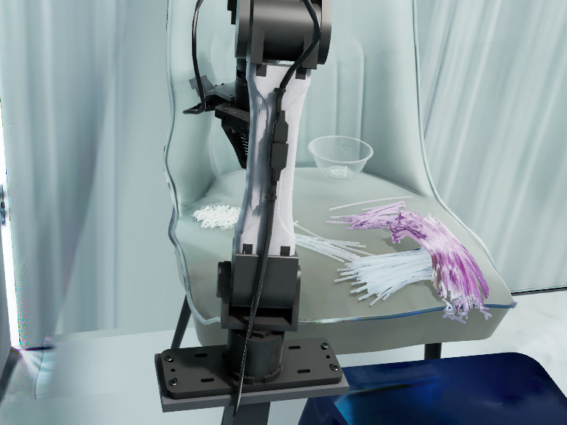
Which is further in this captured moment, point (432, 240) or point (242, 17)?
point (432, 240)

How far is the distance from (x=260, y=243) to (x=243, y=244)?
1.8cm

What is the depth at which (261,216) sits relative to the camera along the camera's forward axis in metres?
0.784

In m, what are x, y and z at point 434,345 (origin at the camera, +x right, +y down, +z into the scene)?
(0.227, 0.200, 1.148)

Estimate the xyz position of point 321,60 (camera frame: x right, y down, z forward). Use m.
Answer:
(0.038, -0.152, 0.761)

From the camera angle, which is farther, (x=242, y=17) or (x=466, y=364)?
(x=466, y=364)

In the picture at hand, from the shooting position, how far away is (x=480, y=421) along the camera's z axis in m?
0.981

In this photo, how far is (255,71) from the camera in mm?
748

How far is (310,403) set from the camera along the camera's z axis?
3.379 feet

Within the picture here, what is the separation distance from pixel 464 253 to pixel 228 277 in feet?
1.307

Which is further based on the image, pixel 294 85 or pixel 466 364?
pixel 466 364

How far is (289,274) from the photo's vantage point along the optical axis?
2.618 ft

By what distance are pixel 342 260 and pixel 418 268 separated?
0.344 ft

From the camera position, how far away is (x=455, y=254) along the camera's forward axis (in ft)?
3.434

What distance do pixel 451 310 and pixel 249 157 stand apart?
40.0 cm

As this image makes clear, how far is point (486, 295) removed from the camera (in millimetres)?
1037

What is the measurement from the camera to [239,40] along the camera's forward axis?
73.7 centimetres
